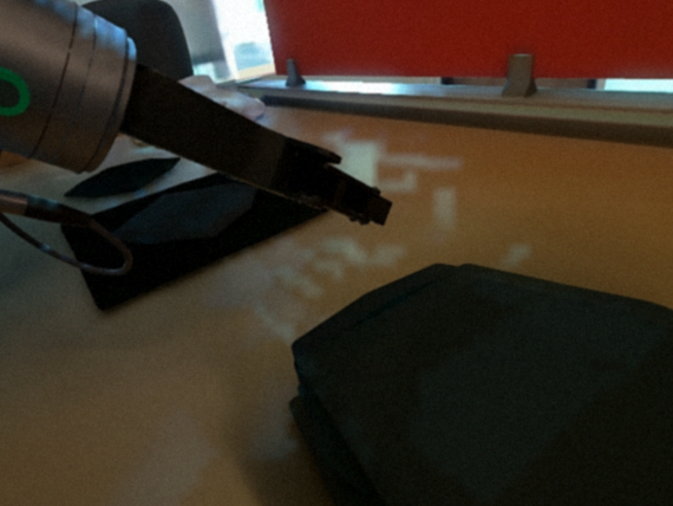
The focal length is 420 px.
Could you check if pixel (501,339) is closer to the camera than 50 cm? Yep
What's the range from the camera to pixel (2,134)? About 13 cm
Pixel (63,17) is it farther from camera than the dark grey polygonal sheet seen at (155,226)? Nope
Depth to pixel (600,464), please. About 15 cm
What's the z-distance of pixel (190,144) from the camera? About 17 cm
